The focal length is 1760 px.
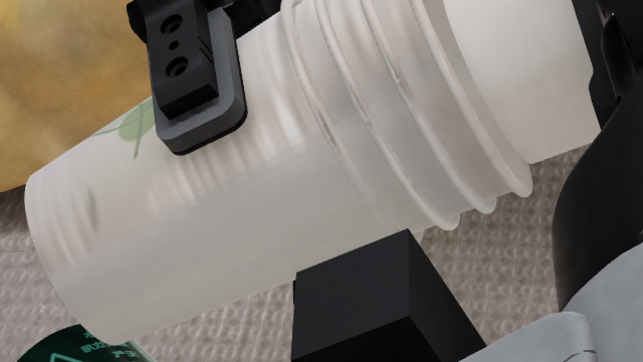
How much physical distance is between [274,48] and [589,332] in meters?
0.15

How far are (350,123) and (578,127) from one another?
5.7 cm

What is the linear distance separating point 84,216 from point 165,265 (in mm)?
24

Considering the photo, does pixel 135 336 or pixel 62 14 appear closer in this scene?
pixel 135 336

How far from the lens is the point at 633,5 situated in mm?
355

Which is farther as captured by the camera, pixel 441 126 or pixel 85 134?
pixel 85 134

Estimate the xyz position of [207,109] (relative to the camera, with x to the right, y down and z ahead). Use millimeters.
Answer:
(-27, -17, 424)

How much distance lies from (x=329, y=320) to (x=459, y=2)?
12.6 cm

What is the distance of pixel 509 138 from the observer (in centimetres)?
43.4

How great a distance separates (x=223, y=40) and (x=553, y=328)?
15.5 cm

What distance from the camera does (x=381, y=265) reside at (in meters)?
0.34

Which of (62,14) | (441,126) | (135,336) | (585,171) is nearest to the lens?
(585,171)

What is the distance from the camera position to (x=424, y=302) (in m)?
0.33

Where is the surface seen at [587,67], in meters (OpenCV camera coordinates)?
(0.063, -0.027, 0.421)

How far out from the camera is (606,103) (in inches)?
15.05

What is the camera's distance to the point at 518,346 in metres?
0.32

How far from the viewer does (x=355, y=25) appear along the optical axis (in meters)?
0.43

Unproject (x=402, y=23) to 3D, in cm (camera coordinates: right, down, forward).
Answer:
(1.9, -3.8, 42.3)

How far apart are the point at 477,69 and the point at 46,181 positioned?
117mm

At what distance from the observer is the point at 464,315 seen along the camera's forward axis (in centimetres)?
35.5

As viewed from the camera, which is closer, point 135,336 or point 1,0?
point 135,336

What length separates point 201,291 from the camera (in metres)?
0.45

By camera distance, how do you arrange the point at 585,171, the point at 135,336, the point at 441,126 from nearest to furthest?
the point at 585,171
the point at 441,126
the point at 135,336
